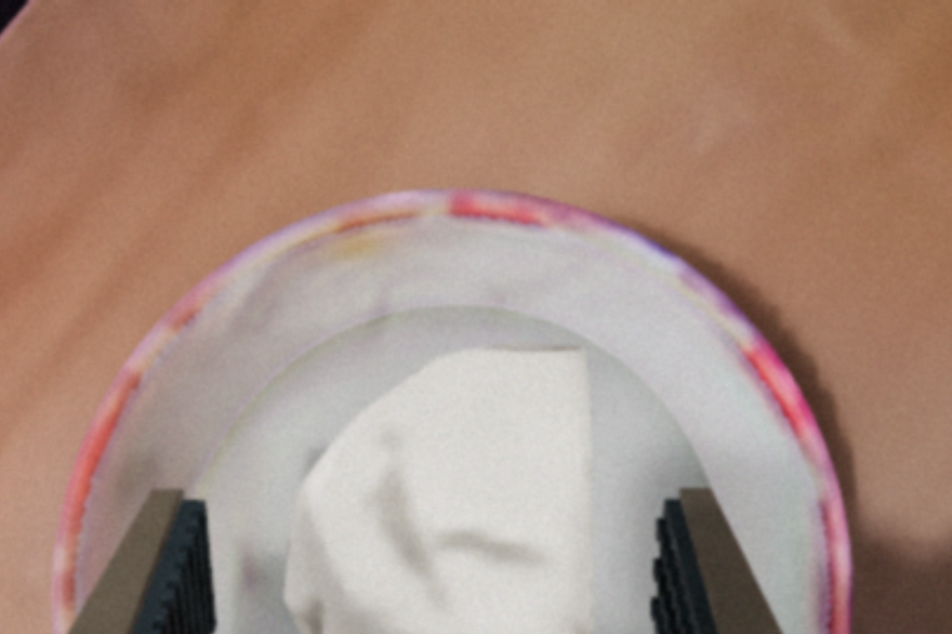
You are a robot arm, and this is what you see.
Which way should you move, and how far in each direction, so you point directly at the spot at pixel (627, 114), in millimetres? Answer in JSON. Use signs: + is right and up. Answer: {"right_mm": 36, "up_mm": 32}
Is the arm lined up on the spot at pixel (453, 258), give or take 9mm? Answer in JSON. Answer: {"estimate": false}
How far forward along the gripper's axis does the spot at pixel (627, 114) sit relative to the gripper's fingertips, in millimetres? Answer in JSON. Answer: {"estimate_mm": 107}
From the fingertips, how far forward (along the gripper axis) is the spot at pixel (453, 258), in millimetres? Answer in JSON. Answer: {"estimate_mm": 50}
